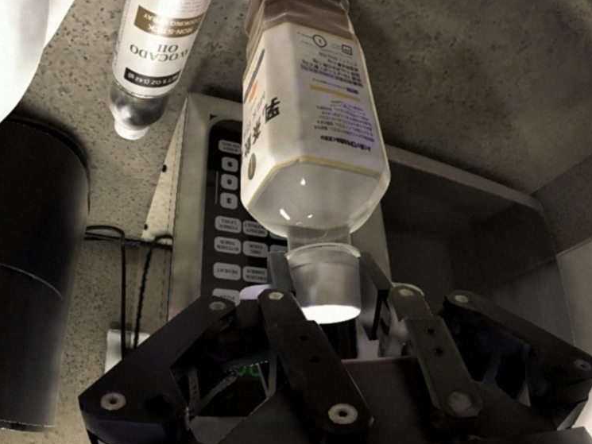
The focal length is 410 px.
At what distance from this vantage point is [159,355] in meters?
0.092

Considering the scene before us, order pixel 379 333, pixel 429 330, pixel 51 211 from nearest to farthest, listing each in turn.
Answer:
pixel 429 330 < pixel 379 333 < pixel 51 211

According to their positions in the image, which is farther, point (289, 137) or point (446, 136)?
point (446, 136)

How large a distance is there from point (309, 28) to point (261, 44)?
0.026 metres

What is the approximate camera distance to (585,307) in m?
0.441

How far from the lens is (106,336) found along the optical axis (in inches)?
21.11

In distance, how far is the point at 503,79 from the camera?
0.335 m

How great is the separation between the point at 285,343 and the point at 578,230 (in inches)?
20.67

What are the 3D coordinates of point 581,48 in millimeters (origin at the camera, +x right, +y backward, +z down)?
(269, -291, -158)

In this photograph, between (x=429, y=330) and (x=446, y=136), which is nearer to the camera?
(x=429, y=330)

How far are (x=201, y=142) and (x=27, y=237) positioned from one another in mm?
177

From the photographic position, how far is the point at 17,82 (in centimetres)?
5.0

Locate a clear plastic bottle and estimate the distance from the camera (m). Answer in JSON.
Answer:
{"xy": [301, 117], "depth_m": 0.159}

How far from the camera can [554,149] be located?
0.437 m

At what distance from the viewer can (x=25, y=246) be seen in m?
0.291

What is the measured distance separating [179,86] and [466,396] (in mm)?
326

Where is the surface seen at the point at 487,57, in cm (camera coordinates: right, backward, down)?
(17.1, -31.2, -14.2)

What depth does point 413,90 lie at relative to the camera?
35.2 cm

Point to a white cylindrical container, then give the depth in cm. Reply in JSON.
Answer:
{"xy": [138, 88], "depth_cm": 25.9}
